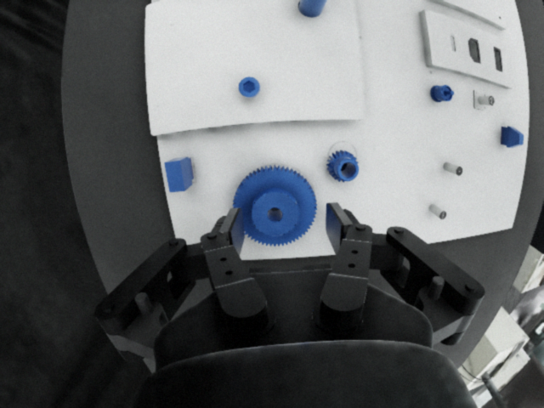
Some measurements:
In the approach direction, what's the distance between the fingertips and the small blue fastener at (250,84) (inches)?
Close to 0.4 inches.

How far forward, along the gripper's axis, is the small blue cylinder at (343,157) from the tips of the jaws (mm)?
Around 19 millimetres forward.

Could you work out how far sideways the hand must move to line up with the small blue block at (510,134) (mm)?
Maybe 221 millimetres to the right.

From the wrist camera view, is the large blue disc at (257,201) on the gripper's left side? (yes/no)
Yes

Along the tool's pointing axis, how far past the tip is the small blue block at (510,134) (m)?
Around 0.020 metres to go.

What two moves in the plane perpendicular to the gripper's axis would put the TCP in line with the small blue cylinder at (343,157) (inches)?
It's 1.6 inches to the right and 1.5 inches up in the gripper's frame.

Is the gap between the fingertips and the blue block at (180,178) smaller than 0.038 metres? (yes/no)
No

